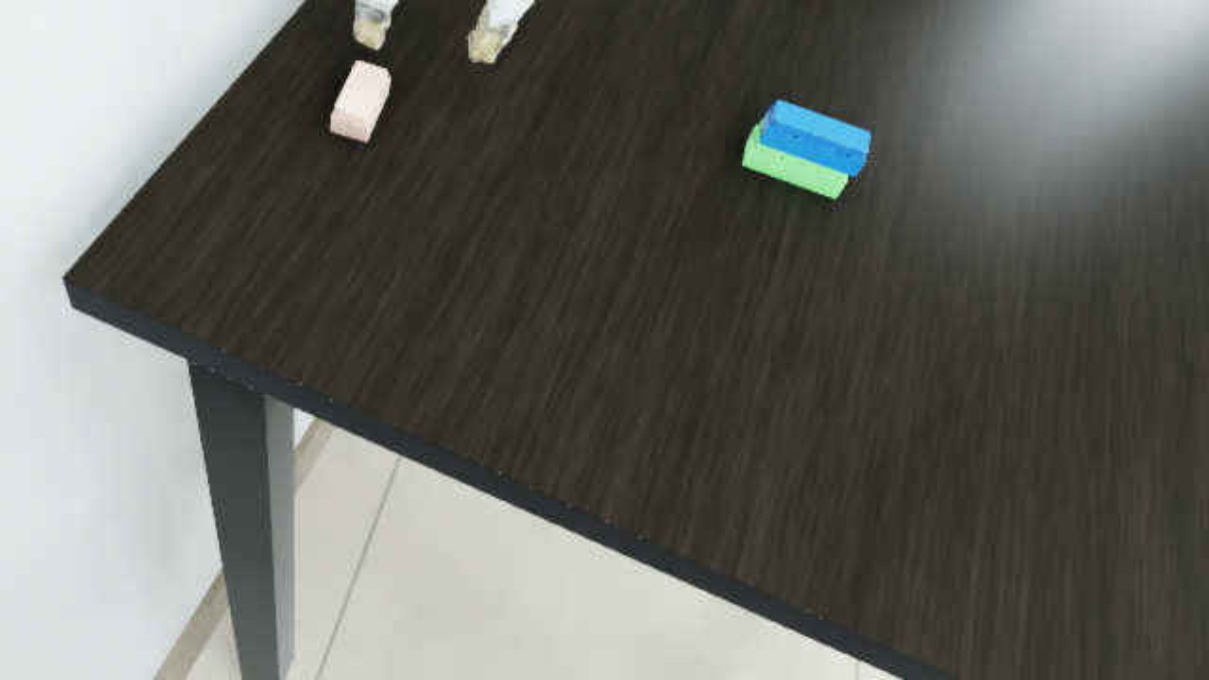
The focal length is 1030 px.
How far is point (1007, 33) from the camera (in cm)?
70.1
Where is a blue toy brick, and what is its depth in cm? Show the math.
Pixel: (847, 140)
Opposite edges: (763, 119), (865, 155)
Size in the image = √((865 − 763)² + (155 − 119)²) = 108 px
Real size ≈ 5.7 cm
Distance = focal length × real size ÷ size in the image = 1030 × 5.7 ÷ 108 = 54.4 cm
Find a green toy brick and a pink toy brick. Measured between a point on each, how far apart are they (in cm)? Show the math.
Green toy brick: at (775, 159), depth ≈ 56.3 cm
Pink toy brick: at (357, 114), depth ≈ 50.2 cm
Offset across the image ≈ 21.3 cm
Depth offset = 56.3 − 50.2 = 6.1 cm
Distance = √(offset across the image² + depth offset²) = √(21.3² + 6.1²) = 22.2 cm
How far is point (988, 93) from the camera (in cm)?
66.1
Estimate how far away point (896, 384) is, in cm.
51.8
